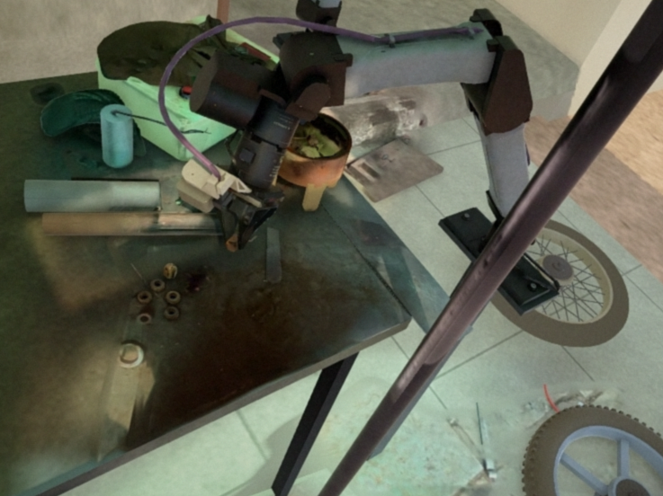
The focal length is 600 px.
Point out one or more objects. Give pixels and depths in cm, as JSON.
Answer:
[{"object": "dark metal pole", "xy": [577, 155], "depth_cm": 57.2}, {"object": "grey pipe", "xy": [114, 202], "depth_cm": 90.8}, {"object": "brown wooden handle", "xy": [165, 221], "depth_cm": 90.8}, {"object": "flat square slab", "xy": [385, 169], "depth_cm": 249.4}, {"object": "spoked motorcycle wheel", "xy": [611, 316], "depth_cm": 212.4}, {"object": "grey blade", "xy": [275, 275], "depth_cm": 93.0}]

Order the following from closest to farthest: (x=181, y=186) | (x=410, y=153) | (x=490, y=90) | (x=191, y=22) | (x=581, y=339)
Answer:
(x=181, y=186) < (x=490, y=90) < (x=191, y=22) < (x=581, y=339) < (x=410, y=153)

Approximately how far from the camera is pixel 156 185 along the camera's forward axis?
3.055 ft

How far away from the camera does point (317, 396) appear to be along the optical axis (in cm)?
115.9

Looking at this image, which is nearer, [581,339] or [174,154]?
[174,154]

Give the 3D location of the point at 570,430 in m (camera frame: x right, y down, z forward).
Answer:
(0.726, 0.556, 1.806)

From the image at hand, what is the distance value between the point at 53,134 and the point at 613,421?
176.1 centimetres

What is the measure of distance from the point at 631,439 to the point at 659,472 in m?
0.126

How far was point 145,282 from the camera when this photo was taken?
865 mm

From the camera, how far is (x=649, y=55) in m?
0.490

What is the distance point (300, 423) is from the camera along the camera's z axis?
4.138ft

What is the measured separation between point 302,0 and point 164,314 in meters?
0.744

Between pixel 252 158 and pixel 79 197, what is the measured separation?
33.9 centimetres

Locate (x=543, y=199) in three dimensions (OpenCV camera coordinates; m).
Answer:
(0.220, -0.050, 0.619)

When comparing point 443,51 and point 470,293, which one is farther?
point 470,293

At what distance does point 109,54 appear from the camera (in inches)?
40.52

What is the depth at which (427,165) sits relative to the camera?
2.585 metres

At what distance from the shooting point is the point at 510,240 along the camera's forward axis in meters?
0.671
